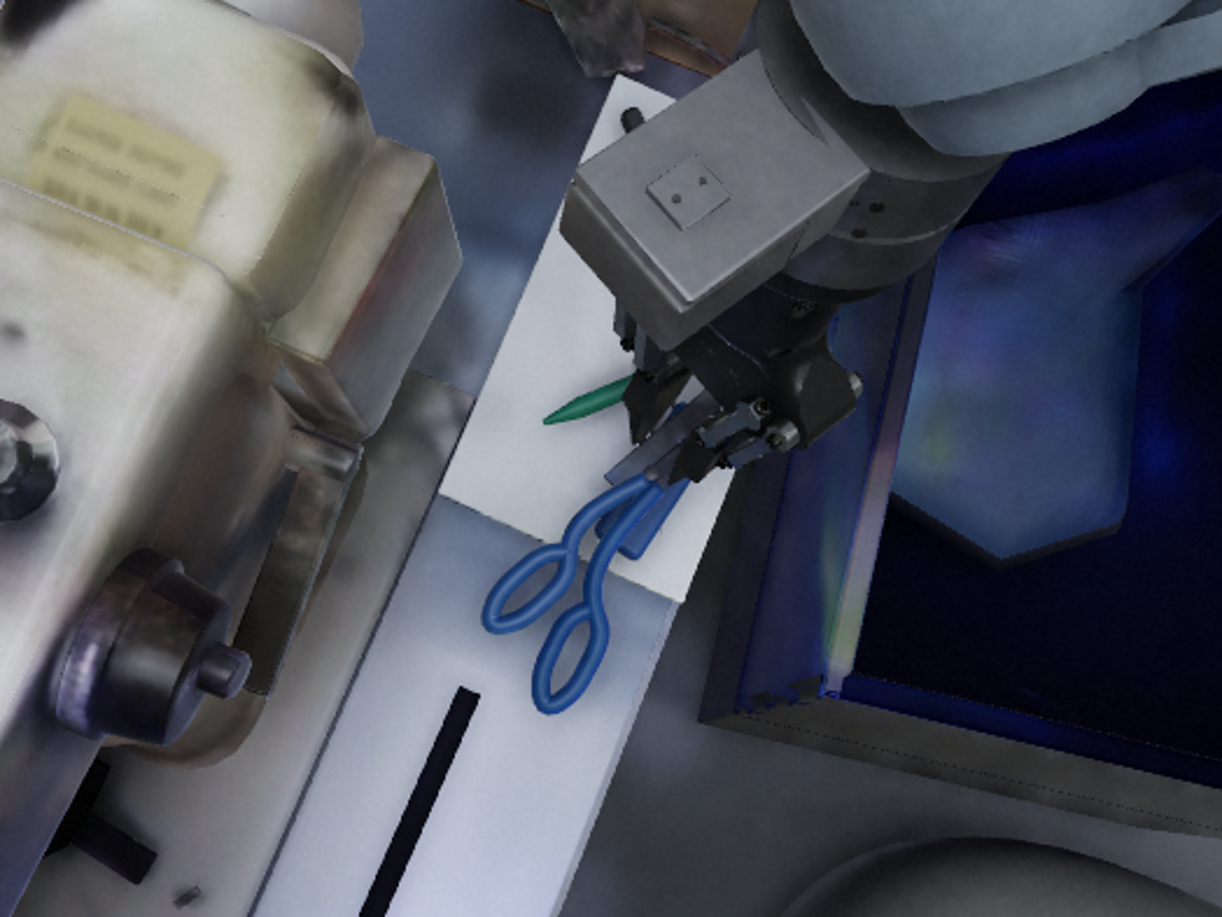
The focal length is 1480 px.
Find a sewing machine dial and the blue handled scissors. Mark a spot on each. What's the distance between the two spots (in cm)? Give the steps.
Sewing machine dial: at (173, 647), depth ≈ 40.0 cm
Blue handled scissors: at (654, 465), depth ≈ 59.0 cm
Gap in the image plane ≈ 14.3 cm
Depth gap = 59.0 − 40.0 = 19.0 cm
Total distance = √(gap in the image plane² + depth gap²) = √(14.3² + 19.0²) = 23.8 cm
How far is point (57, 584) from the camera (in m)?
0.387
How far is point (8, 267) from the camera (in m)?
0.396
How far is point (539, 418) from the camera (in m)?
0.621
